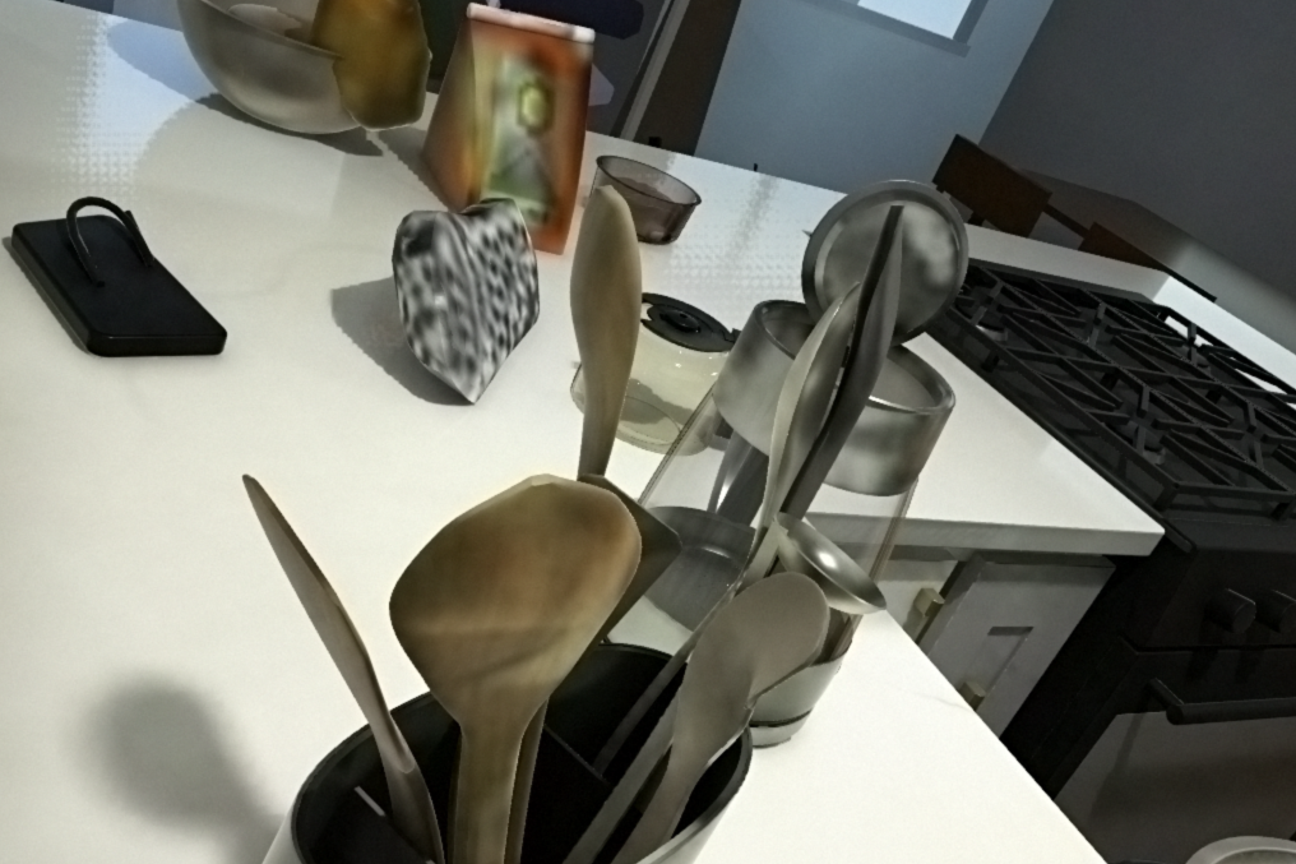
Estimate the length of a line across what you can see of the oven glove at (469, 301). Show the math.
Physical size ≈ 14.3 cm
Edges: (457, 213), (483, 391)
Apparent size = sqrt((483 - 457)^2 + (391 - 213)^2) = 180 px
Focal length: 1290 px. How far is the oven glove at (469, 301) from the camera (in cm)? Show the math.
Depth = focal length * physical size / apparent size = 1290 * 14.3 / 180 = 102.5 cm
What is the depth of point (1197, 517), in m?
1.41
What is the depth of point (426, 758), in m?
0.52
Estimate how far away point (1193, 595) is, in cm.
135.3
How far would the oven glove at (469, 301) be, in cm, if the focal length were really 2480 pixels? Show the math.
Depth = focal length * physical size / apparent size = 2480 * 14.3 / 180 = 197.0 cm
